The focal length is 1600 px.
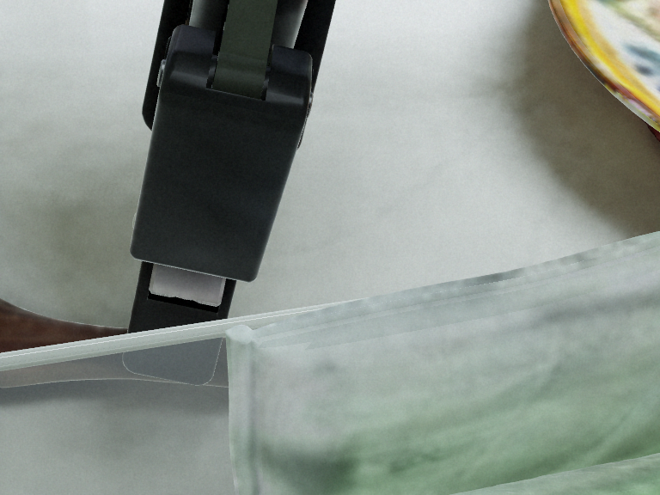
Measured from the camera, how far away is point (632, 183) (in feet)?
1.63

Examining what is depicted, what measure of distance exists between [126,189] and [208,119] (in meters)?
0.18

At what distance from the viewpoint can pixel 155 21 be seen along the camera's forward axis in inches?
21.71

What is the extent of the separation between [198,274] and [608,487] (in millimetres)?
100

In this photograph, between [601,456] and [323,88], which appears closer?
[601,456]

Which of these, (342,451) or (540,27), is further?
(540,27)

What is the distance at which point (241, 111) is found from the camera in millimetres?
292

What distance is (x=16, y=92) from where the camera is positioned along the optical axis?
0.51 meters

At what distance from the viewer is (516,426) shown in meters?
0.33

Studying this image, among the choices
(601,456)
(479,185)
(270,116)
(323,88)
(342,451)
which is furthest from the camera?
(323,88)

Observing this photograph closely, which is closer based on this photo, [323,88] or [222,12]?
[222,12]

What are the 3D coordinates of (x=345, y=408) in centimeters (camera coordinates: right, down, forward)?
(0.3, 3.1, 31.1)

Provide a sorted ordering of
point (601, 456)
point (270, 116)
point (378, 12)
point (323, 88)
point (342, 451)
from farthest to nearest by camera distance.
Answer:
point (378, 12) > point (323, 88) > point (601, 456) > point (342, 451) > point (270, 116)

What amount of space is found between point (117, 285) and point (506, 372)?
15.4cm

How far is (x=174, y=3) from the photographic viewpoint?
1.091ft

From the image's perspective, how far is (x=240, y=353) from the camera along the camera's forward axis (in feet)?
0.98

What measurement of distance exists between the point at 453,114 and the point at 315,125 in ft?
0.15

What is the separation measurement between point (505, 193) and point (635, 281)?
0.17 metres

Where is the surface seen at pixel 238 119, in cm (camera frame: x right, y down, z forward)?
(-1.7, -2.3, 29.3)

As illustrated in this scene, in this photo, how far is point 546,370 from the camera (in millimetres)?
321

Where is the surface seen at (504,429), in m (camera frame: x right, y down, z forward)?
(0.036, 0.038, 0.331)

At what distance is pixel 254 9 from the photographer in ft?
1.00
